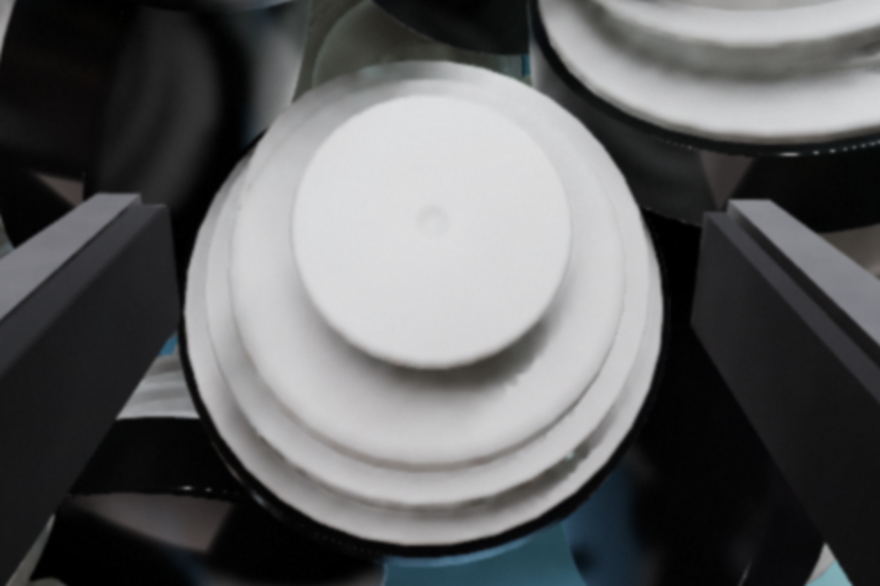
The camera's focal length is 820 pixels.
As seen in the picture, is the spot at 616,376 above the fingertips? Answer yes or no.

no

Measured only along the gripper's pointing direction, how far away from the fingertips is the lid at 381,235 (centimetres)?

0.9

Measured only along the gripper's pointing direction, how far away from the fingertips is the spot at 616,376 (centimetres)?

1.7

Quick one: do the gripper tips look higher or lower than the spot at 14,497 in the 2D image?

higher

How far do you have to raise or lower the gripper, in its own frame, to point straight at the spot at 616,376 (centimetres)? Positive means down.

2.3

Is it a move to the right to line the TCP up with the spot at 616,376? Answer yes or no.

yes

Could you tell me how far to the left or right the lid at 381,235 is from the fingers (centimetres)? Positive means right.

-0.6

